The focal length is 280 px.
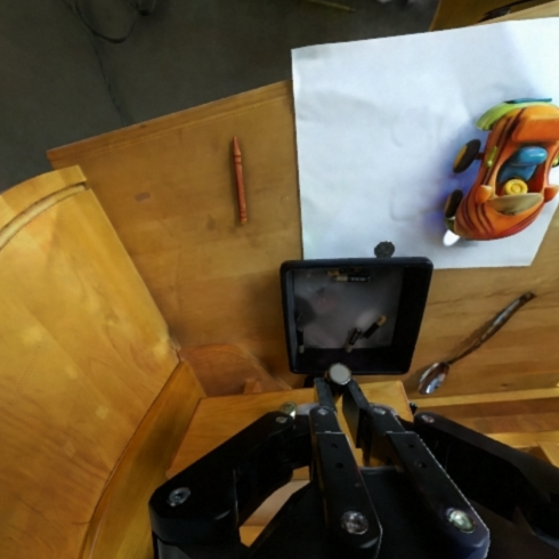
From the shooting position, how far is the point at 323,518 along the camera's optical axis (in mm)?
60

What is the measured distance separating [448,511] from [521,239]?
378mm

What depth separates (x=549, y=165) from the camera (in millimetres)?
260

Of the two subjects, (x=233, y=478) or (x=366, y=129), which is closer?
(x=233, y=478)

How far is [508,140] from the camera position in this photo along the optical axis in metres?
0.254

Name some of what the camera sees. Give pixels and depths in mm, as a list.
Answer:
- metal spoon [431, 378]: 414 mm
- black open box [302, 305]: 392 mm
- orange toy car [505, 184]: 270 mm

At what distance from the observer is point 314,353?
0.415 meters

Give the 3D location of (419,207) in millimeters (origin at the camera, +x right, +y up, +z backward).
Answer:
(161, 74, -326)

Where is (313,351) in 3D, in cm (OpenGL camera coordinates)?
(5.7, -12.0, -41.8)

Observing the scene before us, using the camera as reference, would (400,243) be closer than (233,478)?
No

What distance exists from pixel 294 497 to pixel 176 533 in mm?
33

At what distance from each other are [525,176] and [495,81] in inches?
3.42

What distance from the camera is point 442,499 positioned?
0.058m

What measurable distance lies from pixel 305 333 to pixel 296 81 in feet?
0.946

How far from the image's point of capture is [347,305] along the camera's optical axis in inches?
15.08

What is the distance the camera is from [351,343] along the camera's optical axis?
15.63 inches

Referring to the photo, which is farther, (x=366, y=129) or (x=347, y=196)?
(x=347, y=196)

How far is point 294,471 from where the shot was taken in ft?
0.624
